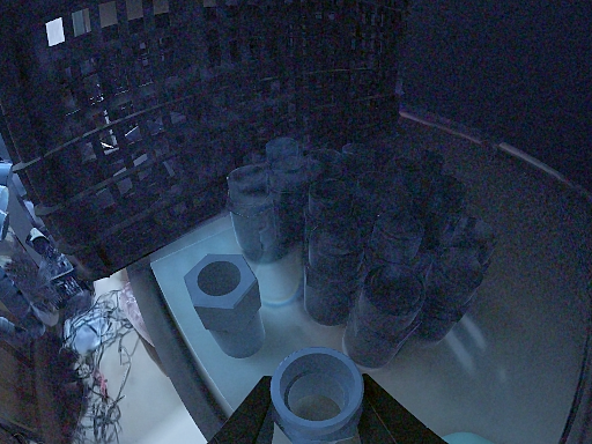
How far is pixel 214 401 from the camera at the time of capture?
0.113 m

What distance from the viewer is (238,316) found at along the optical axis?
0.098m

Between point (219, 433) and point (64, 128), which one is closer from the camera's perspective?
point (219, 433)

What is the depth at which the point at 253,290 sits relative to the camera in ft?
0.340

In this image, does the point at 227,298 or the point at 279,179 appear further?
the point at 279,179

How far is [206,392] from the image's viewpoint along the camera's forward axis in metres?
0.117

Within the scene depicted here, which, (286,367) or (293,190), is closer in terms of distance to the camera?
(286,367)

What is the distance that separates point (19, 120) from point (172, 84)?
10.7cm

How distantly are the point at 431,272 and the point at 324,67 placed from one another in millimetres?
207

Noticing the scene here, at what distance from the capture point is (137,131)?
0.327 meters

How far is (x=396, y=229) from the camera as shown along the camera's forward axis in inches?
5.50

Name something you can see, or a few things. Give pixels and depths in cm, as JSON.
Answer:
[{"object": "dark basket", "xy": [44, 155], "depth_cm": 10.4}, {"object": "blue pipe fitting", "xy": [311, 367], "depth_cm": 7.7}]

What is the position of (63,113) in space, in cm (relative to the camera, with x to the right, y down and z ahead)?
(-14.0, -6.5, 10.5)

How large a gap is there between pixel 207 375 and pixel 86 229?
5.21 inches

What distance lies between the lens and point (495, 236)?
0.376 ft

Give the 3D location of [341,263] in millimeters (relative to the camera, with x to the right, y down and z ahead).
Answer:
(19, 17, 110)

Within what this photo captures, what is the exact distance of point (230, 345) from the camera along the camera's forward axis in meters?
0.115

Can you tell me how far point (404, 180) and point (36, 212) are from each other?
0.862 feet
